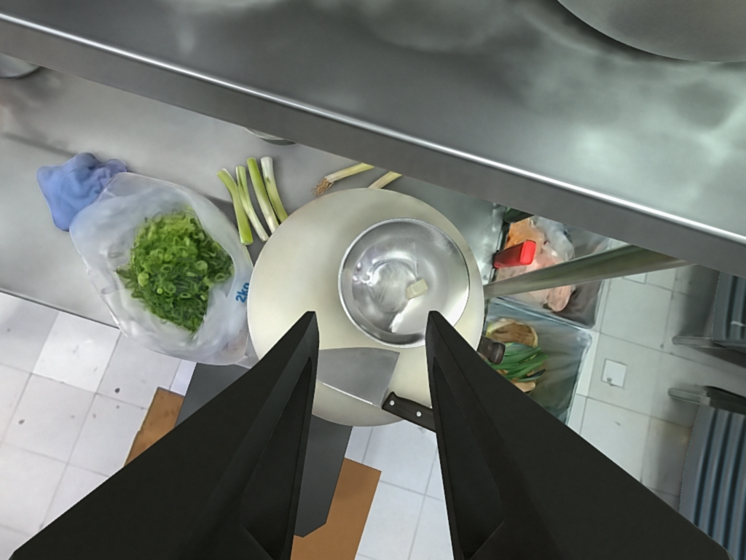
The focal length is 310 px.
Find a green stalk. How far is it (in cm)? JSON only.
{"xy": [244, 229], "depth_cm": 56.5}
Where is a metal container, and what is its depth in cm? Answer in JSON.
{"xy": [361, 270], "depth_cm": 47.2}
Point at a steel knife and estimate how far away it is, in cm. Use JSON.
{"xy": [360, 373], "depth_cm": 45.6}
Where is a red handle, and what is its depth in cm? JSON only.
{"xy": [508, 255], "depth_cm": 52.4}
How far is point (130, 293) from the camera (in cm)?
55.5
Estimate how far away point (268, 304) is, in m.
0.472
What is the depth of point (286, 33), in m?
0.129
